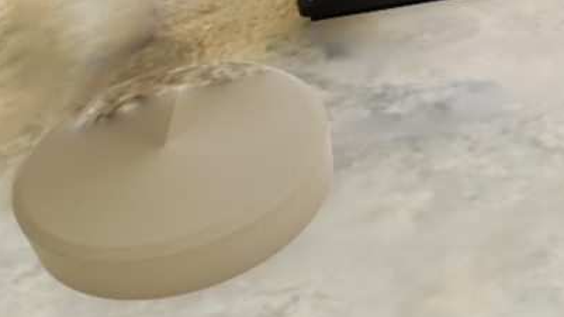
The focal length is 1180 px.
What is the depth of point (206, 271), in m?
0.704
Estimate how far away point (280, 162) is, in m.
0.731
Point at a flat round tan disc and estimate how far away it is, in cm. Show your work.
Pixel: (260, 138)
Endpoints: (22, 232), (328, 130)
Span in pixels = √((328 - 22)² + (232 - 130)²) = 323 px
Actual span ≈ 20.4 cm
Depth = focal length · actual span / span in pixels = 1180 · 20.4 / 323 = 74.5 cm
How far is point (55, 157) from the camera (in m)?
0.804
